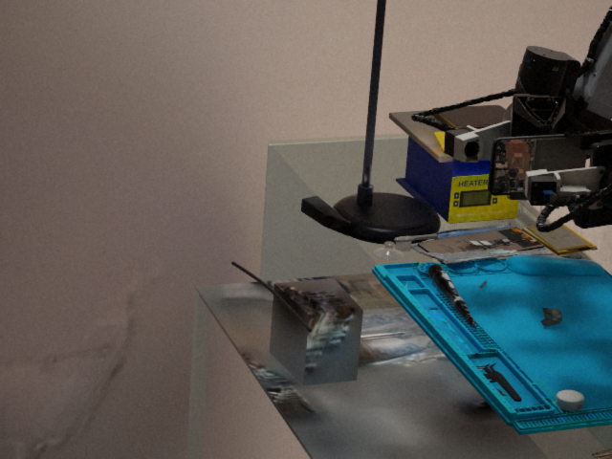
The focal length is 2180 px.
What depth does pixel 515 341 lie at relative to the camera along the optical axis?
2.671 m

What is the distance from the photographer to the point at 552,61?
278.5 centimetres

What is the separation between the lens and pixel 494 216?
3047 mm

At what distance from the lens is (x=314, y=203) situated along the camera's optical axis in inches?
118.60

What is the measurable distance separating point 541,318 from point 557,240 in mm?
268

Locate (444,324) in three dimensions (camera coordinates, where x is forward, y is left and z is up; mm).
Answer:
(2703, -171, -118)

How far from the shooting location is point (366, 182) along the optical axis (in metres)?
2.993

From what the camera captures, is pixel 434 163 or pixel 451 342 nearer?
pixel 451 342

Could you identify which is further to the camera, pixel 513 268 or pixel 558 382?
pixel 513 268

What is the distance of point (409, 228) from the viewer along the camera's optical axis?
294.8 cm

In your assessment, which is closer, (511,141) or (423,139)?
(511,141)

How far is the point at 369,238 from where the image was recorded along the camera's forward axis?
2.939 metres

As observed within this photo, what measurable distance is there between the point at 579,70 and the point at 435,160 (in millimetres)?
308

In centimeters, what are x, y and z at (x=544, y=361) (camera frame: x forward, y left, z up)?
(262.3, -28.6, -15.9)

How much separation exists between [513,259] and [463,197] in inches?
6.51

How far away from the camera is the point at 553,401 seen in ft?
8.292

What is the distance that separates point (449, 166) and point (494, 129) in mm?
265
